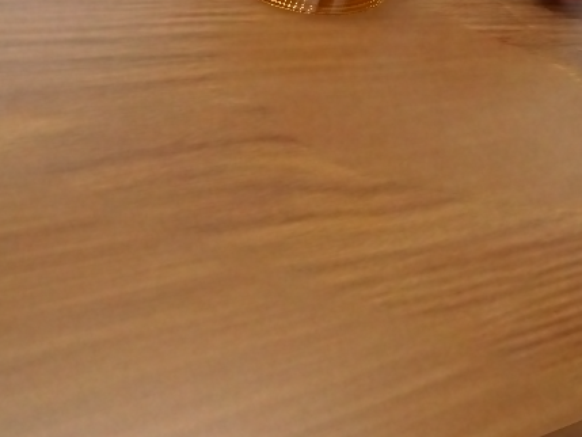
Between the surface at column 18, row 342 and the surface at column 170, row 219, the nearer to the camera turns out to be the surface at column 18, row 342.
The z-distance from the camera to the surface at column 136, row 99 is seventeen centimetres.
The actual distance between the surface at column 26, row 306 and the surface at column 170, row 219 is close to four centimetres.
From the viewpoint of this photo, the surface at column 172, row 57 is eighteen centimetres away.
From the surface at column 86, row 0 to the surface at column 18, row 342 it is twelve centimetres.
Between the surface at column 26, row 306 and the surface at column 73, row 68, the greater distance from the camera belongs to the surface at column 73, row 68.
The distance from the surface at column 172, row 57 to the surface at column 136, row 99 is two centimetres.
